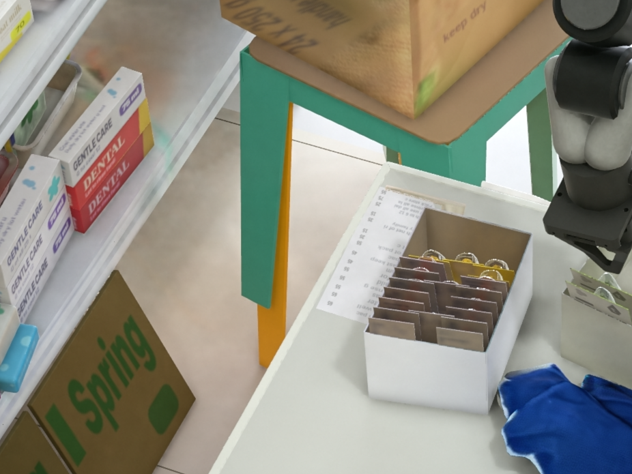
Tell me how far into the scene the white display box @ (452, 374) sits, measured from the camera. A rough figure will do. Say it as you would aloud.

two hundred four centimetres

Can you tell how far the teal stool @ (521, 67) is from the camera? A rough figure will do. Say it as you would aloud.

two hundred seventy-three centimetres

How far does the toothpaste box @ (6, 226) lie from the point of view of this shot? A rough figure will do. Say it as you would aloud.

two hundred eighty-two centimetres

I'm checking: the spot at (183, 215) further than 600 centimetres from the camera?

no

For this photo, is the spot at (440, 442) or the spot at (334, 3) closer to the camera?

the spot at (440, 442)

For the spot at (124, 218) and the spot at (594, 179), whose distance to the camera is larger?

the spot at (124, 218)

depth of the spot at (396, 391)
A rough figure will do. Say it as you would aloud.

two hundred eight centimetres

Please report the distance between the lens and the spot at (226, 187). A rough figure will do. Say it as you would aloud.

three hundred forty-two centimetres

